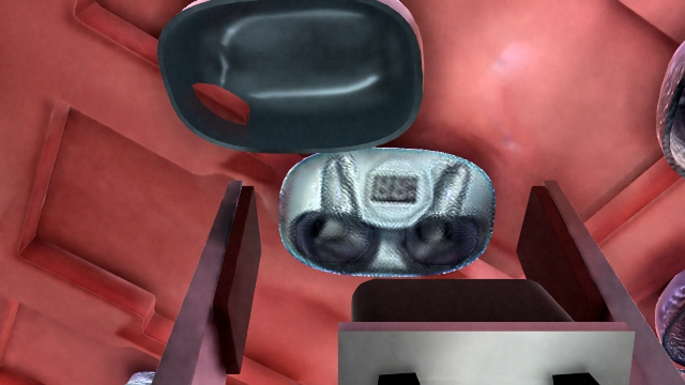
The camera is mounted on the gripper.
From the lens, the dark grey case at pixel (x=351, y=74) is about 14.7 cm away.
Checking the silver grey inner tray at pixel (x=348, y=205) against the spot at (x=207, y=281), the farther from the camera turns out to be the silver grey inner tray at pixel (x=348, y=205).
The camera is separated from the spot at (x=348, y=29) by 14.1 cm.
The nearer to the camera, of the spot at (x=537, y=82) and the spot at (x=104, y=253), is the spot at (x=537, y=82).
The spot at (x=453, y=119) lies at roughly 15.2 cm from the camera.
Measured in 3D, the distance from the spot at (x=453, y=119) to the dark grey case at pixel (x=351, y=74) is 3.0 cm.
